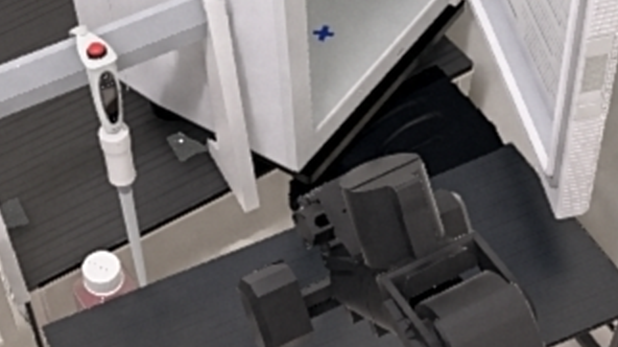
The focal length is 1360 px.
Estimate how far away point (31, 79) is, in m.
1.286
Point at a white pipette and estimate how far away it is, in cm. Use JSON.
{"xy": [116, 127], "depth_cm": 130.4}
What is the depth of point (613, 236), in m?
1.515
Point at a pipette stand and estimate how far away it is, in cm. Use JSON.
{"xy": [206, 6], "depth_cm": 129.8}
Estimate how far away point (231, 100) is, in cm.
137.2
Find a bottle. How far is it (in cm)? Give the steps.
Pixel: (98, 278)
Endpoints: (90, 255), (107, 298)
Apparent size = √((107 − 90)² + (298 − 255)²) = 46 px
Physical size ≈ 4.9 cm
Distance = focal length × physical size / apparent size = 1360 × 4.9 / 46 = 144.9 cm
